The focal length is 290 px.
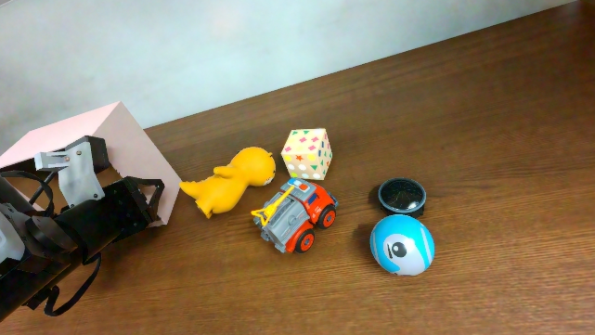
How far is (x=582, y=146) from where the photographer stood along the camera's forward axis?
368mm

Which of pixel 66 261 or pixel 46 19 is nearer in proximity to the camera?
pixel 66 261

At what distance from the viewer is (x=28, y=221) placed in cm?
20.0

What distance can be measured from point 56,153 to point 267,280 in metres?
0.291

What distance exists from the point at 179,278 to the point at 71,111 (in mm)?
635

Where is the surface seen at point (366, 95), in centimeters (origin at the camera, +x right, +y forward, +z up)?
(13.5, 57.9, 14.6)

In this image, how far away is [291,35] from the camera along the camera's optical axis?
0.624 meters

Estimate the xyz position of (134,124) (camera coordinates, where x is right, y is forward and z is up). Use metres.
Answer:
(-0.263, 0.438, 0.069)

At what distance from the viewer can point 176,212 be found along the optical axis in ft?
1.577

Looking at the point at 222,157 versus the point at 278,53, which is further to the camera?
the point at 278,53

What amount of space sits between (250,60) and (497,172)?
525mm

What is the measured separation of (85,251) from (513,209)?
1.514 feet

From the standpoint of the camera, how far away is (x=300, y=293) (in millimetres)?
328

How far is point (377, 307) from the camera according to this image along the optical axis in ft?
0.980

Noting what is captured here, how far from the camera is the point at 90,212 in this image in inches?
11.87

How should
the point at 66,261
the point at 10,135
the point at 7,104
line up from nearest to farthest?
the point at 66,261 < the point at 7,104 < the point at 10,135

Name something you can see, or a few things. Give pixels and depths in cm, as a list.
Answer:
- blue ball [401, 257]: 27.8 cm
- cream patterned cube [311, 157]: 41.3 cm

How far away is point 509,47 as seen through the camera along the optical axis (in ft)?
1.833
